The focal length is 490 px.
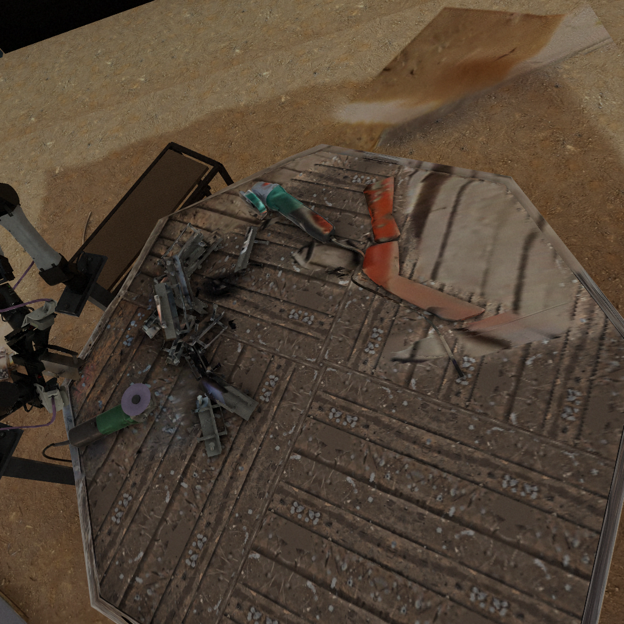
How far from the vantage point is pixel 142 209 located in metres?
2.128

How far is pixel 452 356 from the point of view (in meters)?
1.266

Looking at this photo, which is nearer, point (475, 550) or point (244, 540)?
point (475, 550)

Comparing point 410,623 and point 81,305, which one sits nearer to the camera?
point 410,623

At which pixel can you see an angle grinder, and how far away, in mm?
[259, 195], 1543 mm

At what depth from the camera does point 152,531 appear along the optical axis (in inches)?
50.02

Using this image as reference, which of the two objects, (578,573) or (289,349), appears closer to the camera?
(578,573)

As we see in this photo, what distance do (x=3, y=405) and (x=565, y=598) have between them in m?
1.230

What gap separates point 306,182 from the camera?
5.306ft

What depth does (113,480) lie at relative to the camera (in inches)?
53.34

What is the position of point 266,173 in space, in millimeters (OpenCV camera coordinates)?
(-155, -472, 1677)

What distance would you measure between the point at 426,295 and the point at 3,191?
118.0 centimetres

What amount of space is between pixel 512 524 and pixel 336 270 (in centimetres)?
78.6

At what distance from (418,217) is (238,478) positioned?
893 mm

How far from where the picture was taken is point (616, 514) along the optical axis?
1054 mm

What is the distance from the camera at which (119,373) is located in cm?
148.1

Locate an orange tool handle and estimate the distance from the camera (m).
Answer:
[386, 263], 1.404 m

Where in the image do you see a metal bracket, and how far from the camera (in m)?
(180, 345), 1.399 m

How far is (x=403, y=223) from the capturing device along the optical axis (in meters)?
1.460

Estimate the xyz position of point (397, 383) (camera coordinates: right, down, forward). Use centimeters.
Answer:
(22.1, 18.6, 127.4)
